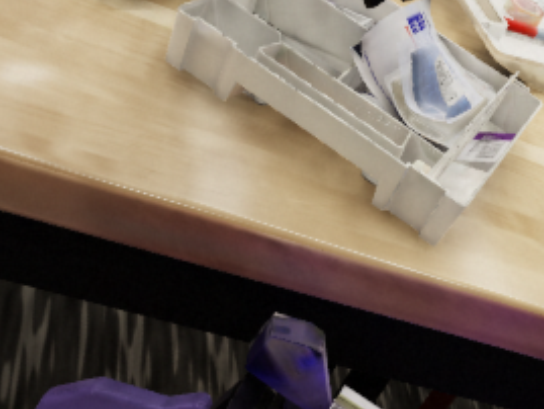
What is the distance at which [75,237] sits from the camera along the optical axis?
53.1 cm

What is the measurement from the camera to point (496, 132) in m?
0.66

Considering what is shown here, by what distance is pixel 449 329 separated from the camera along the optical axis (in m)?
0.55

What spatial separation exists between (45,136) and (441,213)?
0.767ft

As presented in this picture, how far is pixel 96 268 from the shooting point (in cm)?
54.6

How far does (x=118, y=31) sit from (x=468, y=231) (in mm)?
272

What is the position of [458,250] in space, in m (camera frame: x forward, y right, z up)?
(0.549, 0.123, -0.030)

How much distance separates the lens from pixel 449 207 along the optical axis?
519 mm

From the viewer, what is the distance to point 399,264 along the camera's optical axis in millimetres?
518

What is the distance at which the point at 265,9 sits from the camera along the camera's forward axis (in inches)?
25.68

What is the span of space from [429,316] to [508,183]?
154mm

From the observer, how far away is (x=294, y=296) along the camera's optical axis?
1.809 ft

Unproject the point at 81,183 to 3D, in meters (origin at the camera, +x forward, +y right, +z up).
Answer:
(0.485, -0.099, 0.012)
